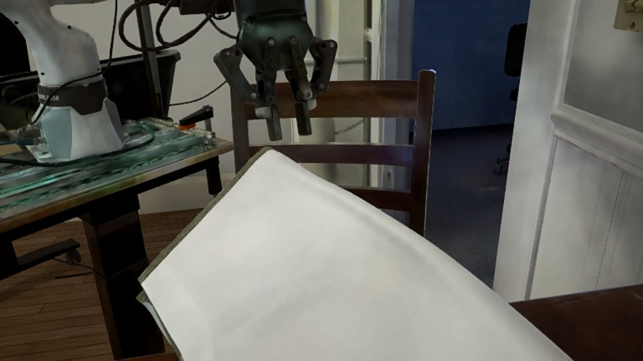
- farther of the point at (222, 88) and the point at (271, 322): the point at (222, 88)
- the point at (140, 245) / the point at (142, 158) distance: 20.7 cm
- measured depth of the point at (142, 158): 99.1 cm
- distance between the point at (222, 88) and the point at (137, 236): 147.0 cm
